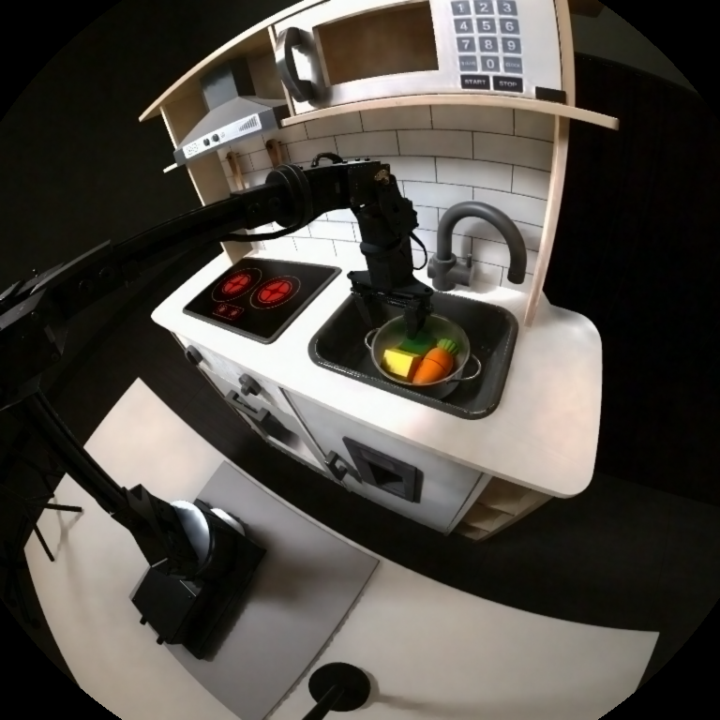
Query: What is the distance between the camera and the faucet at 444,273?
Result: Roughly 38.5 centimetres.
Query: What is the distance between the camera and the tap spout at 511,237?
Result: Roughly 27.3 centimetres.
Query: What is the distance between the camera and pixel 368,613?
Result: Roughly 25.5 centimetres.
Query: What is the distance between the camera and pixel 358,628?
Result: Roughly 24.3 centimetres.
